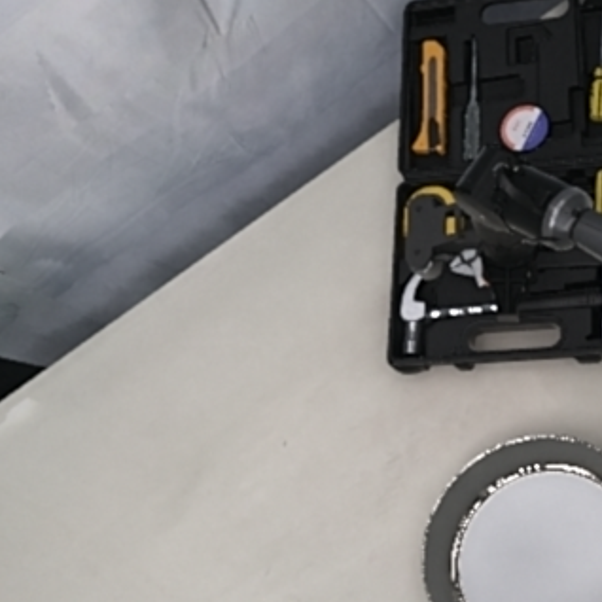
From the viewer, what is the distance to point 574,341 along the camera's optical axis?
2.358 meters

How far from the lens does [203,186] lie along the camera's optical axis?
264.5 cm

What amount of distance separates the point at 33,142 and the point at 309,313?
33.7 centimetres

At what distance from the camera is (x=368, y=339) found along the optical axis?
2470mm

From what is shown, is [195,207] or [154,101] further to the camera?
[195,207]

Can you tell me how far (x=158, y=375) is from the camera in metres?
2.542

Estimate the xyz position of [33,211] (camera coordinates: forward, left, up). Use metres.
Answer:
(2.525, 0.281, 0.094)

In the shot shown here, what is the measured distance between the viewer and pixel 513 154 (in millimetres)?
2170

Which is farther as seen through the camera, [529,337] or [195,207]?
[195,207]

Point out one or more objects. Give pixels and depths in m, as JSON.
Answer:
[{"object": "utility knife", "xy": [438, 53], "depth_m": 2.526}, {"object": "black tool case", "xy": [555, 48], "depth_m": 2.478}]

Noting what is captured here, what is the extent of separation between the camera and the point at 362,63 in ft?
8.579

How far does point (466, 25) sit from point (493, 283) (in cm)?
34.9

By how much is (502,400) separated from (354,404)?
0.158 m

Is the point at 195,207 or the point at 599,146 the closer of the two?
the point at 599,146

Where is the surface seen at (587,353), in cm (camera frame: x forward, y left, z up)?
(234.7, -28.3, -5.1)

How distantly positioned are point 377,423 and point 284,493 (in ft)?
0.392

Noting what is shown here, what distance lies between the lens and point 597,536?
2.306 m

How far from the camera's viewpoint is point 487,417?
239.2 centimetres
